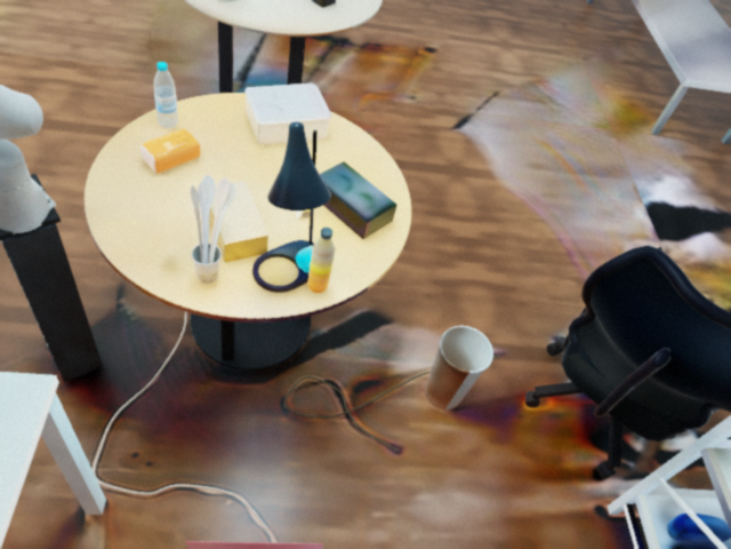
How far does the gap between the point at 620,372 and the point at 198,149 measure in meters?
1.560

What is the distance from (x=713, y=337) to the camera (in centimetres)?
156.1

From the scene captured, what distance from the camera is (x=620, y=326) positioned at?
174.8cm

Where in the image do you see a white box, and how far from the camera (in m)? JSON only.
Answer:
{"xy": [266, 101], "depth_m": 2.104}

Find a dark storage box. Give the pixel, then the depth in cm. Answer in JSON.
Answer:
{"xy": [367, 199], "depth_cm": 190.1}

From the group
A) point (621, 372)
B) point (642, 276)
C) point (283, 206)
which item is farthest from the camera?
point (621, 372)

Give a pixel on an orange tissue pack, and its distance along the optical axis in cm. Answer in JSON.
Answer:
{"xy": [162, 148], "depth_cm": 190.4}

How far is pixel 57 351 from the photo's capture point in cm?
208.7

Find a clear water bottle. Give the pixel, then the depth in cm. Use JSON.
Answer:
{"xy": [165, 119], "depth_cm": 203.8}

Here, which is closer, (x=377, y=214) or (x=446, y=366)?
(x=377, y=214)

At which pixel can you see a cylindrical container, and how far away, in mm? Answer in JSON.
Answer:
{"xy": [446, 383], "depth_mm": 2246}

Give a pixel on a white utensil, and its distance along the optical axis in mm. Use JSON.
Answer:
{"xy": [222, 193], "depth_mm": 1619}

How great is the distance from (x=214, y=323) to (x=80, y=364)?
512 millimetres

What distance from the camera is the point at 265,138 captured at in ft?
6.835

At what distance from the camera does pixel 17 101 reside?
1419mm

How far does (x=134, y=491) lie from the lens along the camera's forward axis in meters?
2.025

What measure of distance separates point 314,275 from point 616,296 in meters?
0.859

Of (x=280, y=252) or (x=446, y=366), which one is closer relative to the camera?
(x=280, y=252)

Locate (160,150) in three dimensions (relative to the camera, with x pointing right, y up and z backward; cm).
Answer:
(-64.0, 38.7, -189.8)

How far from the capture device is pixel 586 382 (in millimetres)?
2073

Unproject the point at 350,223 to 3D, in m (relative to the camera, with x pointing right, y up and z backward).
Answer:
(-0.048, 0.159, -1.901)

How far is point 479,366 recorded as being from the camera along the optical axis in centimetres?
230.0

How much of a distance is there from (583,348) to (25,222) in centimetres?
179.2
